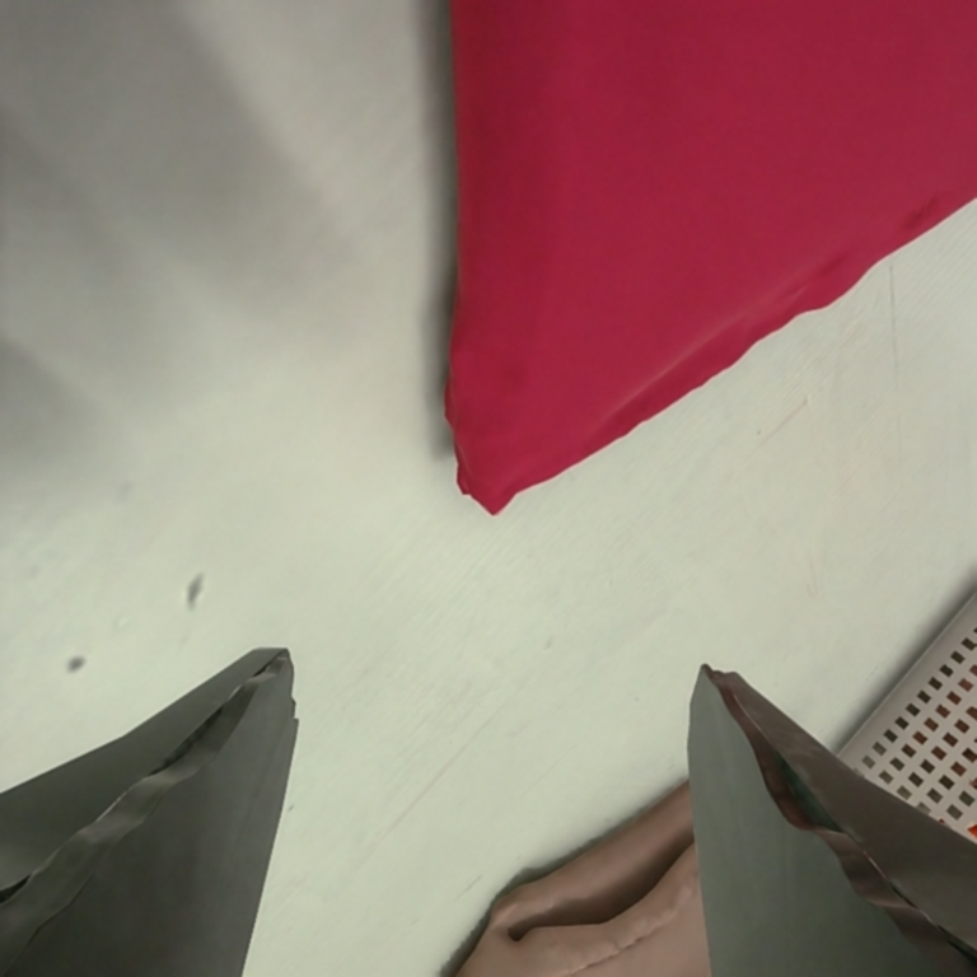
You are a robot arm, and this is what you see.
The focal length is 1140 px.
Question: What lateral offset separates the point at 644,430 from the gripper's fingertips? In meters, please.
Answer: right 0.031

Question: What lateral offset separates the point at 124,48 from the gripper's fingertips? In meters, please.
Answer: left 0.044

Question: What lateral offset separates the point at 671,540 from the gripper's fingertips? In meters, please.
Answer: right 0.045

